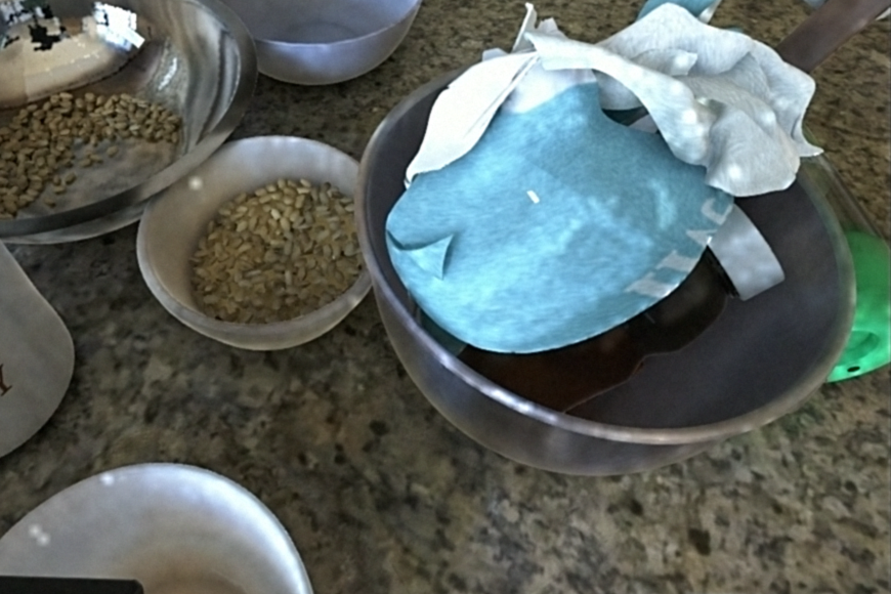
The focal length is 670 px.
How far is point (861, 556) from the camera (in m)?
0.303
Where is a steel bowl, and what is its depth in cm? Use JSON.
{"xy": [79, 28], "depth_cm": 49.8}
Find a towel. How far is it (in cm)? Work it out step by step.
Pixel: (645, 152)
Edge pixels: (525, 18), (716, 230)
Span in pixels = √((716 - 525)² + (230 - 18)²) = 285 px
Physical span ≈ 10.5 cm
Depth = focal length × physical span / span in pixels = 670 × 10.5 / 285 = 24.7 cm
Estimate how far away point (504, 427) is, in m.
0.244
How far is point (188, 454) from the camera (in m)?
0.333
